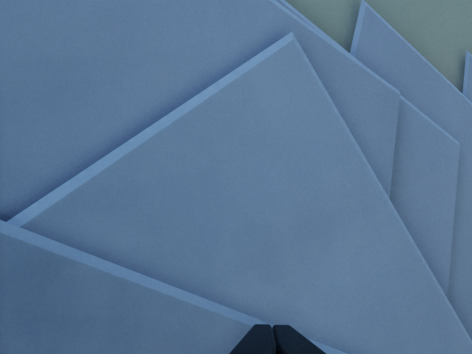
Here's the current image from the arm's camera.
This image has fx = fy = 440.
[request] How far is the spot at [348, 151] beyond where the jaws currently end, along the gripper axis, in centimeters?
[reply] ~8.4 centimeters.
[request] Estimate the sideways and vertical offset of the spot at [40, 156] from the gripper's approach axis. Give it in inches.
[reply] Left by 2.3 inches; up by 1.7 inches.
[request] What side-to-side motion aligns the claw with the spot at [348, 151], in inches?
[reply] Right by 1.5 inches.
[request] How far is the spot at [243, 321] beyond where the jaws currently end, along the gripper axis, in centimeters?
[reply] ~3.2 centimeters.
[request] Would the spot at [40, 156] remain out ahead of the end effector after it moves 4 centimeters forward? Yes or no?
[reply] No.
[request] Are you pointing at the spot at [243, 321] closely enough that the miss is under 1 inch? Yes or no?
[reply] Yes.
